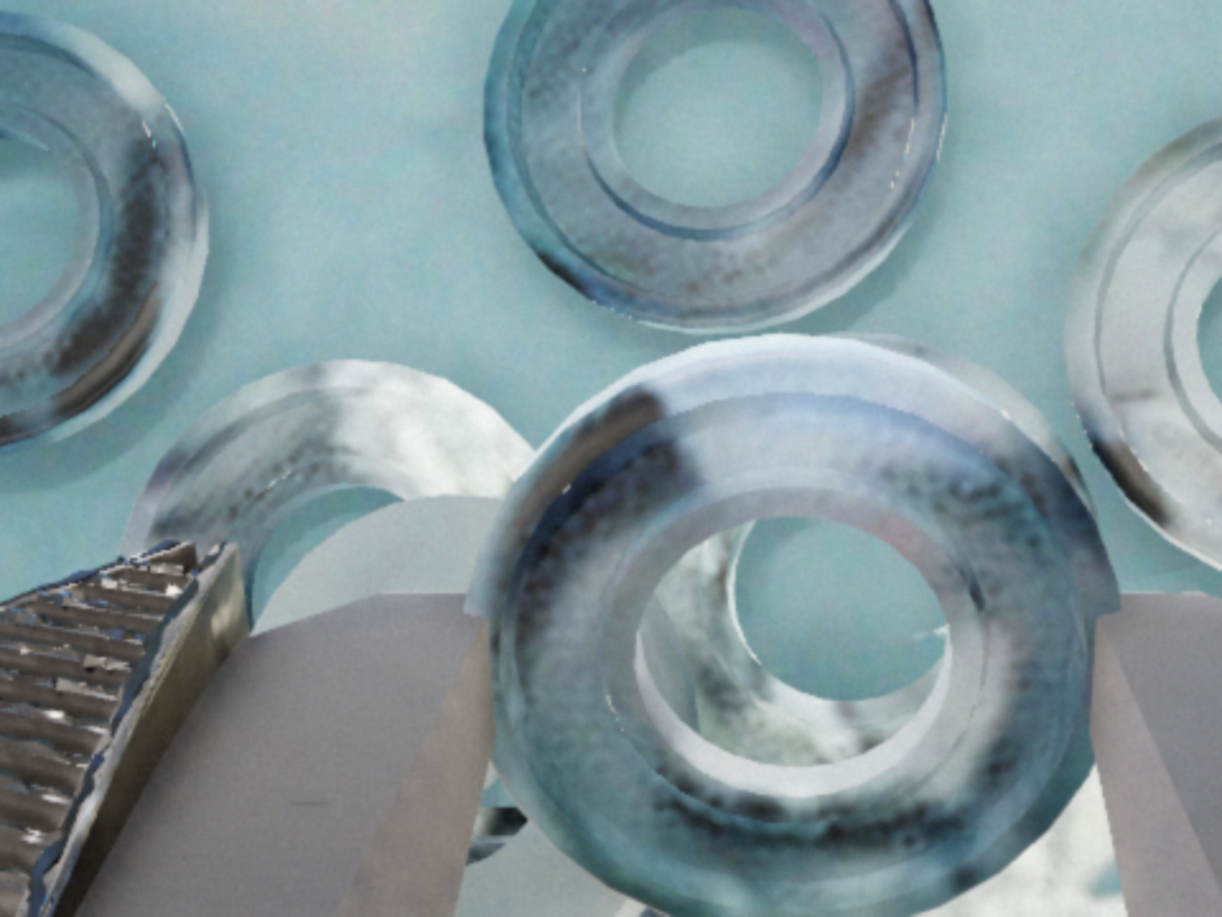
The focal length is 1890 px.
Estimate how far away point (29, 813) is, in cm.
9.8
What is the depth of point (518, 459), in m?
0.188
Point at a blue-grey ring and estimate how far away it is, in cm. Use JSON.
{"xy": [1052, 579], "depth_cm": 13.7}
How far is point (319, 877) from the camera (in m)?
0.095
